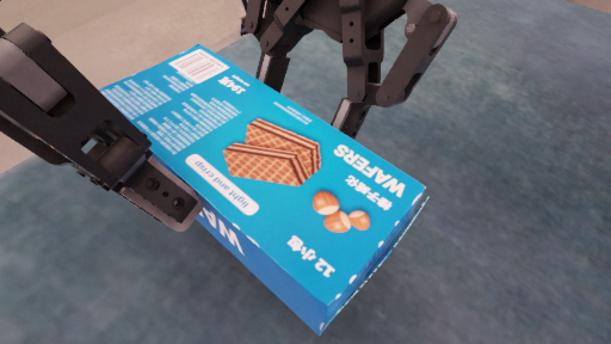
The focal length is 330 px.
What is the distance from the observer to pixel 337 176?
187mm

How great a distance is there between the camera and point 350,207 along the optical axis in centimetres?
17.4

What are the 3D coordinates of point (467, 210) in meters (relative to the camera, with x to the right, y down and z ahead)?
(0.160, 0.038, 0.323)

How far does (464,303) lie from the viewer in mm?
267

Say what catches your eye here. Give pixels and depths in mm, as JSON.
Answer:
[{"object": "blue wafer box", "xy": [224, 121], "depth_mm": 207}]

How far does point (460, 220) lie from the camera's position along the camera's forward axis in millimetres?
316

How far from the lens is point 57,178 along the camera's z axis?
1.063 ft

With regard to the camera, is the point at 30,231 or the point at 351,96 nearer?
the point at 351,96

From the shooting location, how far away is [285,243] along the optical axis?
0.516 feet

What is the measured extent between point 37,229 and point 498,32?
0.672m

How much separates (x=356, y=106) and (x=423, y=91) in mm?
267

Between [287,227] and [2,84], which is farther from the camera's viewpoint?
[287,227]

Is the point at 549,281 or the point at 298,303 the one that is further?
the point at 549,281

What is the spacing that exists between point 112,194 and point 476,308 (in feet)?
1.119

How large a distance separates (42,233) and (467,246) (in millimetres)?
380

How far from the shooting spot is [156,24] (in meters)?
1.864

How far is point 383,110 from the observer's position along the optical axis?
409 mm

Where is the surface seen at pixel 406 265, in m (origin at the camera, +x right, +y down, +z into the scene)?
(0.088, 0.082, 0.285)
